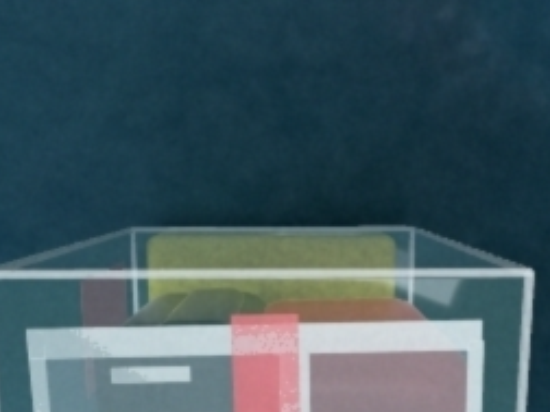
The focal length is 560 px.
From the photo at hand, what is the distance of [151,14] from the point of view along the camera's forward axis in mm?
176

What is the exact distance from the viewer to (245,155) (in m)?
0.177

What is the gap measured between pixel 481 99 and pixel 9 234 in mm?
154

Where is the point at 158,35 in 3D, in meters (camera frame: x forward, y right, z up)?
(0.177, -0.035, 0.050)

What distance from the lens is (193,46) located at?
176 mm

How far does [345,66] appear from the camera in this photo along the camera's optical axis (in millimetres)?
175

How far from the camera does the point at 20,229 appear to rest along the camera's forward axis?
7.10 inches

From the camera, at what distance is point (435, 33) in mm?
174

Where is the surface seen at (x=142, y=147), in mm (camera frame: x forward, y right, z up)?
(178, -41, 17)

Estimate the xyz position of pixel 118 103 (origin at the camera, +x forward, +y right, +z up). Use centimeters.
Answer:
(17.8, -4.8, 3.1)

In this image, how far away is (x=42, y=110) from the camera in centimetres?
17.9

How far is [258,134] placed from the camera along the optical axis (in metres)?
0.177

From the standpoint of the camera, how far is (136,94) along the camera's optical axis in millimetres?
178
